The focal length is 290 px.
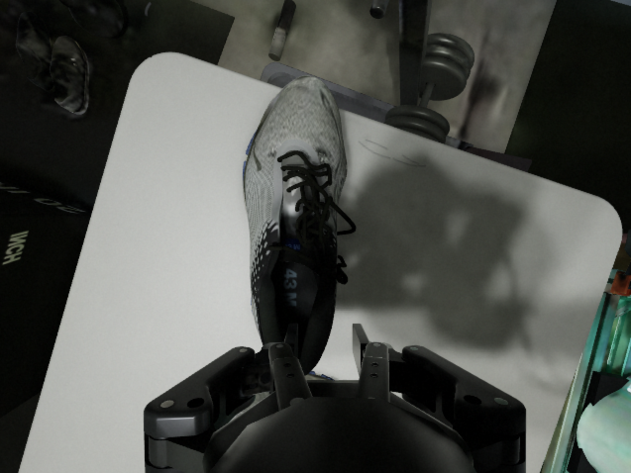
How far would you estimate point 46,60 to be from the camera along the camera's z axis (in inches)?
42.03

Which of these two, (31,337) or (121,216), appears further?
(31,337)

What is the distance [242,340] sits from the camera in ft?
1.097

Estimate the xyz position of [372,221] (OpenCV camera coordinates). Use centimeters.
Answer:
(6.7, -1.8, 33.5)

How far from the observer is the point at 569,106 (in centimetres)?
121.8

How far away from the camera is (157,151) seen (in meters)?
0.320

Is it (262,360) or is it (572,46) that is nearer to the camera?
(262,360)

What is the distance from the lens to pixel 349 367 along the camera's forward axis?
34.2 cm

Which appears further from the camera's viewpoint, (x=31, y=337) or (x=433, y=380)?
(x=31, y=337)

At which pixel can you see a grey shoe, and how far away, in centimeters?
(294,144), 26.3 centimeters

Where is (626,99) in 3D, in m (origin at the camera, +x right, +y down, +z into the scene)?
(1.334, -0.588, 1.228)

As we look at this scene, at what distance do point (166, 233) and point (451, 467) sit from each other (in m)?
0.335

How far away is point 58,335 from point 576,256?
24.15 inches

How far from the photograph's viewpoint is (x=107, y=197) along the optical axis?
12.58 inches

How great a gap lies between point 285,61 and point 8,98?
1085 millimetres

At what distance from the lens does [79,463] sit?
0.333 m

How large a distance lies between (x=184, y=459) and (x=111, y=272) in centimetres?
29.6

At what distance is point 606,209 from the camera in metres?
0.347
